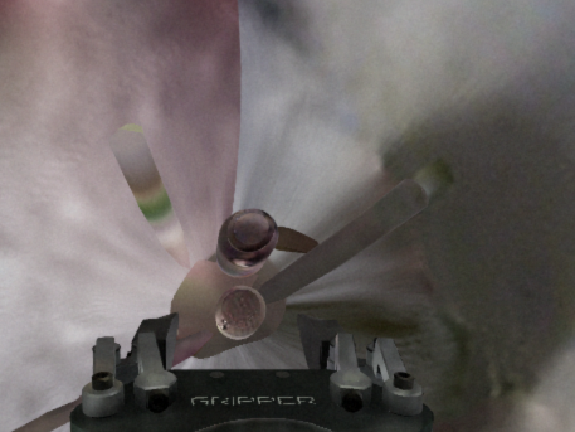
* **closer one (pixel column 38, row 43, the small round-topped cylinder at column 244, row 320):** Pixel column 38, row 43
* **pixel column 244, row 48 vs pixel column 235, row 234 closest:** Pixel column 235, row 234
* **pixel column 136, row 280 vs pixel column 27, row 286 nearer:** Pixel column 27, row 286
